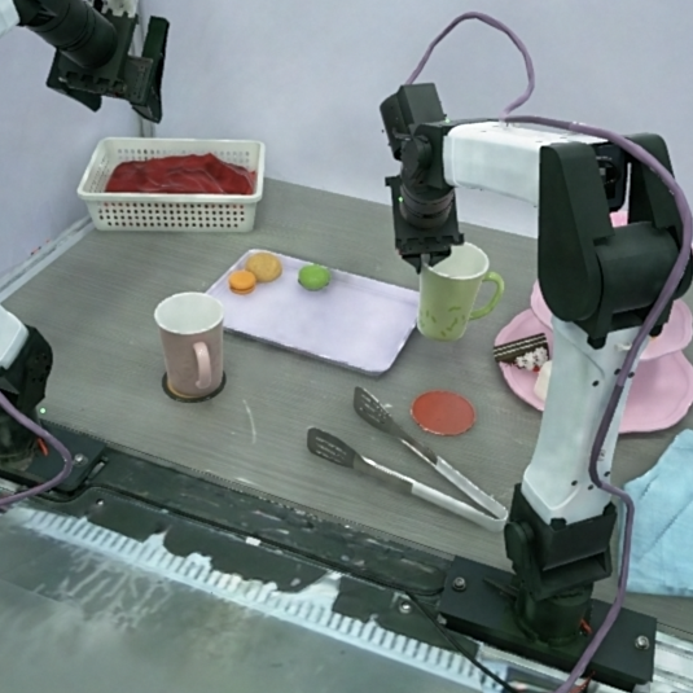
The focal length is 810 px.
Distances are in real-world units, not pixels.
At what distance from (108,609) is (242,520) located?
0.165 m

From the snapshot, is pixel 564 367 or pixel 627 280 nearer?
pixel 627 280

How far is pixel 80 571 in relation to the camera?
826mm

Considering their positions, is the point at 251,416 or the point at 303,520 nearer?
the point at 303,520

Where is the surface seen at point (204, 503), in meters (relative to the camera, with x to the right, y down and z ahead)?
(-0.158, 0.174, 0.906)

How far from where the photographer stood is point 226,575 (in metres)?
0.830

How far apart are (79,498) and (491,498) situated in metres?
0.461

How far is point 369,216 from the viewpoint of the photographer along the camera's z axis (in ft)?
4.684

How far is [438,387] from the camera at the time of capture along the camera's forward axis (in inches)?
42.42

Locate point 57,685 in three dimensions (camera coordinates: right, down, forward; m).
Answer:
(-0.257, 0.302, 0.733)

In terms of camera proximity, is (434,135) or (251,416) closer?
(434,135)

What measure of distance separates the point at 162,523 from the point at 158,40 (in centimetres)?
53.0

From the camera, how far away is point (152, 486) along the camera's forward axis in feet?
3.023

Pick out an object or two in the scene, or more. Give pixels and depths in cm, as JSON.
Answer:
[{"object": "pink mug", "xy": [189, 354], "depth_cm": 98.6}, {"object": "red round coaster", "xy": [454, 421], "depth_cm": 102.3}, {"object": "tan round bun", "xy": [255, 263], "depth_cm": 123.5}, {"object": "white basket", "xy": [96, 194], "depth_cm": 129.3}, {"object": "green mug", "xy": [459, 284], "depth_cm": 98.1}]

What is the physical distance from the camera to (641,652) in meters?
0.758

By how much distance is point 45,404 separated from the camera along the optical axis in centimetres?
101.9

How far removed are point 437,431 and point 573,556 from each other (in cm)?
31.5

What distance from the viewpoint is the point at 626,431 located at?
1.000 meters
